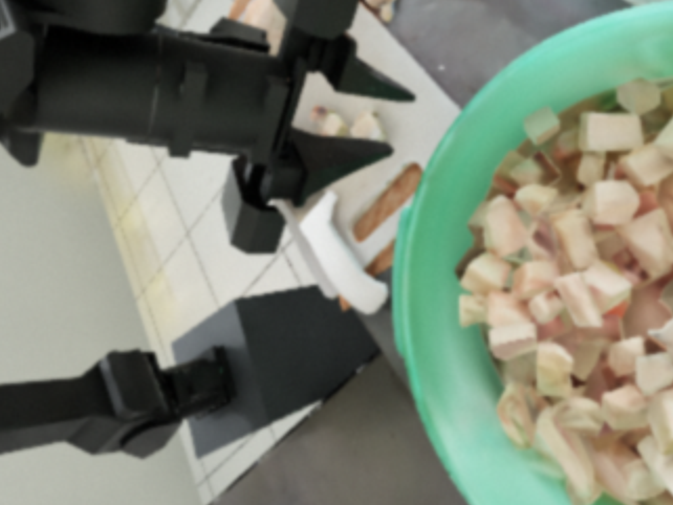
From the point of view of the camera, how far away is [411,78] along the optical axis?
16.79 inches

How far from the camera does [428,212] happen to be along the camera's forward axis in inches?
11.51

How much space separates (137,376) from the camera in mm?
526

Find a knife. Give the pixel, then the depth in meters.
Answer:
(321, 225), 0.500 meters

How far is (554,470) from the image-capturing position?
32.2 centimetres

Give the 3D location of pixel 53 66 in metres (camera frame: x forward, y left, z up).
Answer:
(0.201, 0.119, 0.085)

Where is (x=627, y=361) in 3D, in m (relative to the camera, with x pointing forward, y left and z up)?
(0.258, -0.154, -0.048)

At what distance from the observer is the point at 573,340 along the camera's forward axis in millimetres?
287

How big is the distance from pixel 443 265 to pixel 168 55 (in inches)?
8.21

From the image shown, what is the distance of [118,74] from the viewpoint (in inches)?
8.32

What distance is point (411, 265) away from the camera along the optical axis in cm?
29.3

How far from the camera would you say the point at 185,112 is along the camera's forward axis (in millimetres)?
230
